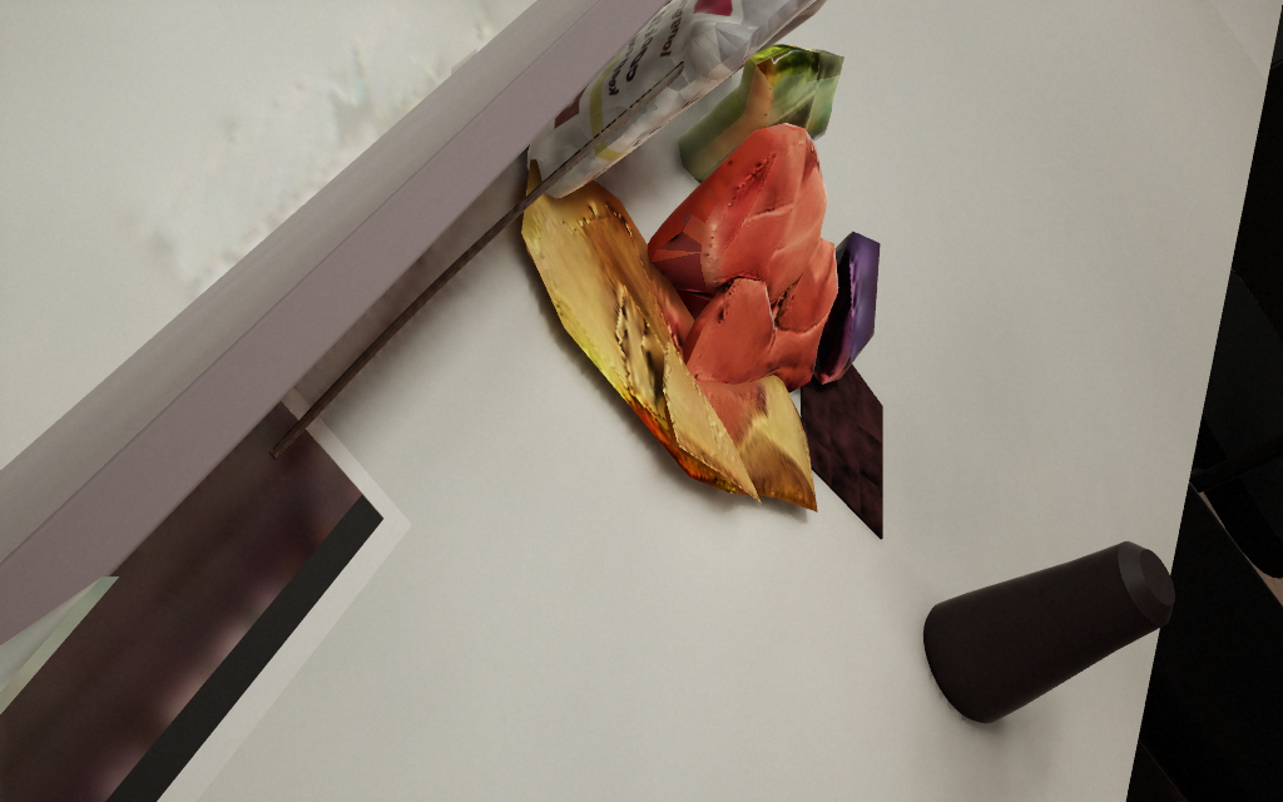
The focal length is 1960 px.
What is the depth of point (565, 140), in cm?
122.1
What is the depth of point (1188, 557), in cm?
241.9
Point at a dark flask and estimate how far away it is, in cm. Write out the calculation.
Position in the image: (1084, 608)
Endpoints: (934, 678), (1163, 563)
Apparent size = sqrt((1163 - 934)^2 + (678 - 563)^2) = 256 px
Physical size ≈ 17.1 cm
Depth = focal length * physical size / apparent size = 1960 * 17.1 / 256 = 130.9 cm
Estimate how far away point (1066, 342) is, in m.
1.761
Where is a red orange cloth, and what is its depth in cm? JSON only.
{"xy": [752, 261], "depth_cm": 127.3}
